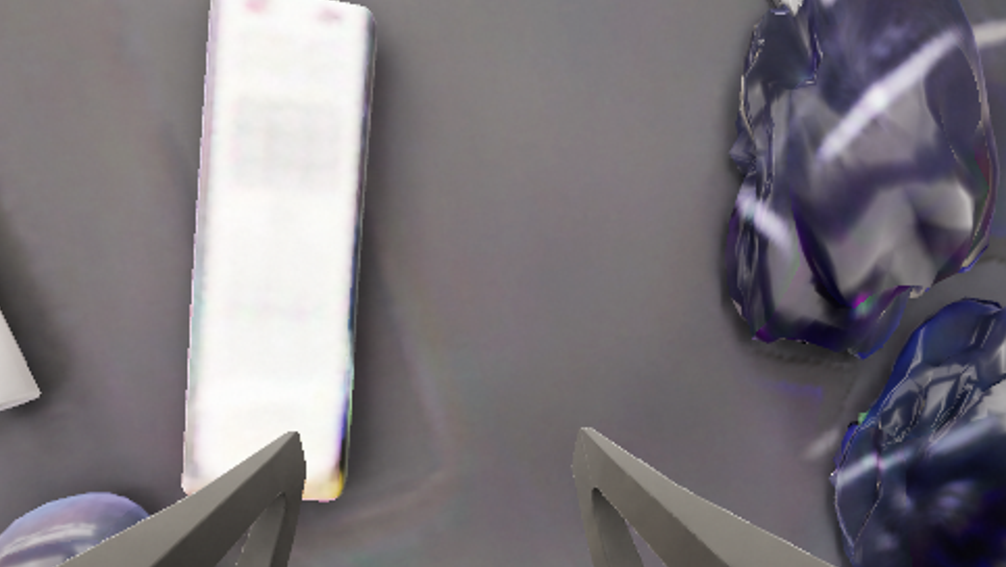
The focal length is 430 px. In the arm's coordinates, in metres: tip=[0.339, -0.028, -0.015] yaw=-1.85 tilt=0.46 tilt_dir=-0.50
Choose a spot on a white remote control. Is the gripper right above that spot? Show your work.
White remote control: at (307, 180)
Spot straight below the gripper: (424, 400)
Offset right in the image ≈ -0.040 m
Offset up in the image ≈ 0.081 m
Image right, in the arm's axes = (cos(yaw), sin(yaw)) = (cos(-1.85), sin(-1.85)) = (-0.276, -0.961)
Image up, in the arm's axes = (-sin(yaw), cos(yaw)) = (0.961, -0.276)
Move = offset right × image right + offset up × image up = -0.040 × (-0.276, -0.961) + 0.081 × (0.961, -0.276) = (0.089, 0.016) m
Target = tip + move = (0.339, -0.028) + (0.089, 0.016) = (0.428, -0.012) m
Length of the move = √(0.089² + 0.016²) = 0.090 m
Lined up (within 0.02 m)? 0.090 ≥ 0.02, so no
